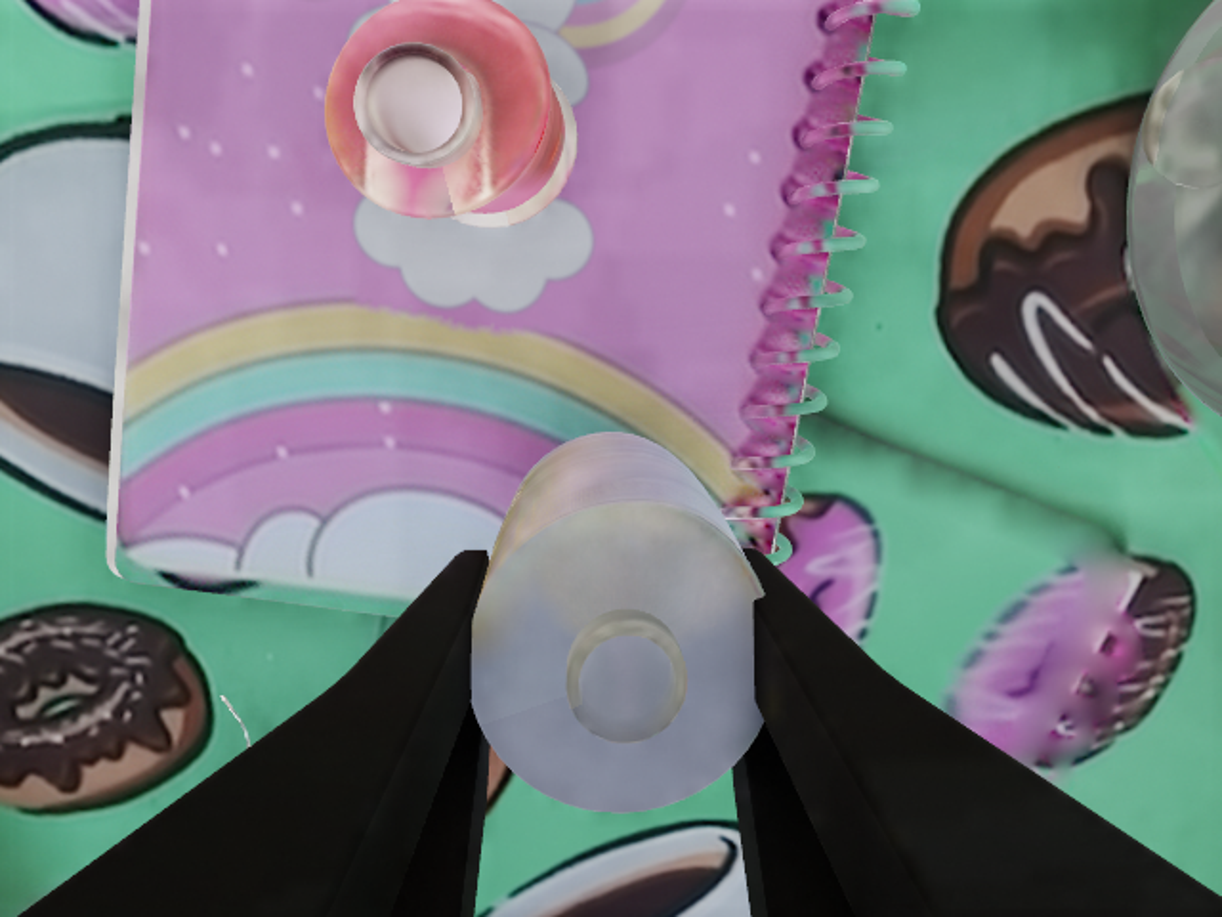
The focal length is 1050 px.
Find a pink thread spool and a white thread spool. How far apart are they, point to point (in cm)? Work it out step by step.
Pink thread spool: at (421, 146), depth: about 11.2 cm
White thread spool: at (619, 684), depth: about 10.3 cm
Difference in the image plane: about 5.9 cm
Depth difference = 11.2 - 10.3 = 0.9 cm
Straight-line distance = sqrt(difference in the image plane^2 + depth difference^2) = sqrt(5.9^2 + 0.9^2) = 6.0 cm
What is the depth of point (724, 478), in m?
0.165
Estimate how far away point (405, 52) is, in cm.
9.0
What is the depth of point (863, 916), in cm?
6.5
